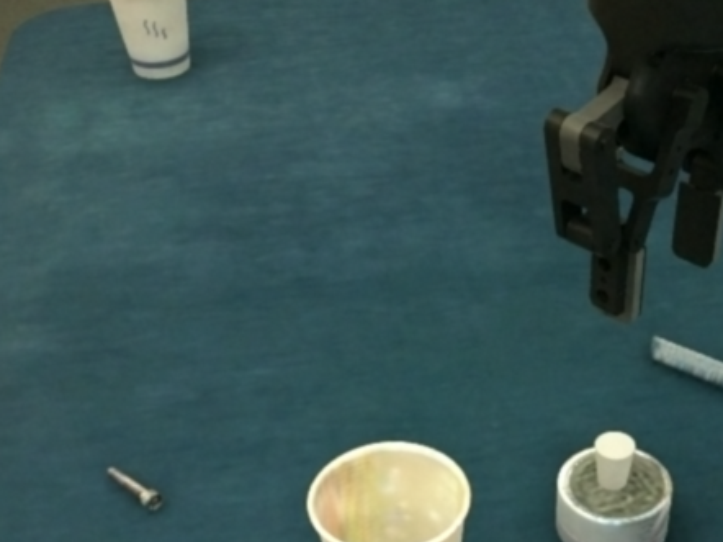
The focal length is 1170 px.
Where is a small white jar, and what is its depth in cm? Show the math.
Pixel: (614, 521)
Endpoints: (558, 496), (670, 501)
Span in the image = sqrt((670 - 558)**2 + (501 - 496)**2) = 112 px
Physical span ~ 5.9 cm
Depth = focal length * physical span / span in the image = 1170 * 5.9 / 112 = 61.6 cm
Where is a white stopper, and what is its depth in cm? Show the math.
Pixel: (615, 459)
Endpoints: (615, 432), (615, 489)
Span in the image = 489 - 432 = 57 px
Physical span ~ 3.0 cm
Depth = focal length * physical span / span in the image = 1170 * 3.0 / 57 = 61.6 cm
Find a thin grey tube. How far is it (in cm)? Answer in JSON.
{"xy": [718, 374], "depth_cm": 72.5}
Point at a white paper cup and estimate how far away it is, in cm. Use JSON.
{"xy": [409, 519], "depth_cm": 59.3}
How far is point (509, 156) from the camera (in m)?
0.96
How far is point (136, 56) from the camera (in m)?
1.07
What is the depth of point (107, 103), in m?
1.05
